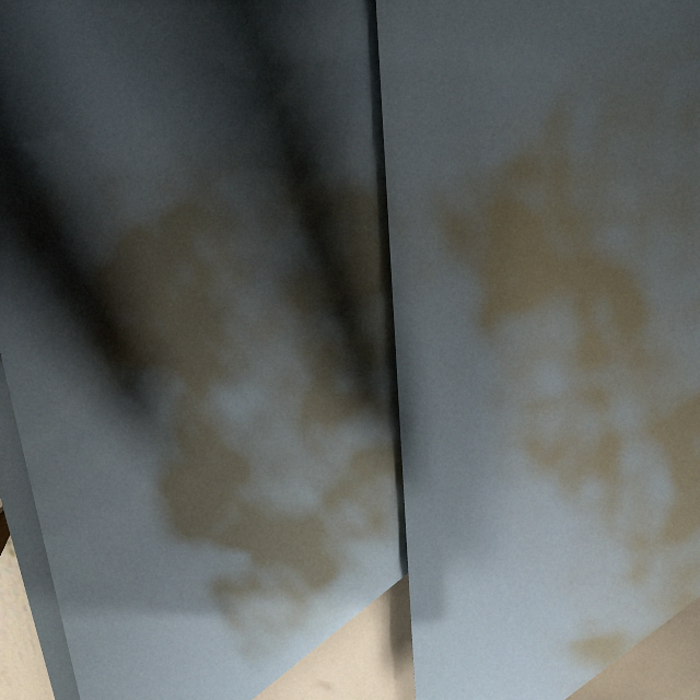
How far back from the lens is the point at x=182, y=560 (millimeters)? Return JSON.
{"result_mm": 106}
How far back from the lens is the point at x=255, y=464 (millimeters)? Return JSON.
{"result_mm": 100}
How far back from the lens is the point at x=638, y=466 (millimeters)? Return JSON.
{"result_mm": 97}
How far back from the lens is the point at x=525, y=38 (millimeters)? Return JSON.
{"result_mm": 76}
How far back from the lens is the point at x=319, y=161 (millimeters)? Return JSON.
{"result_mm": 83}
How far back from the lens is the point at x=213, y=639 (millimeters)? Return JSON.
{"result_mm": 112}
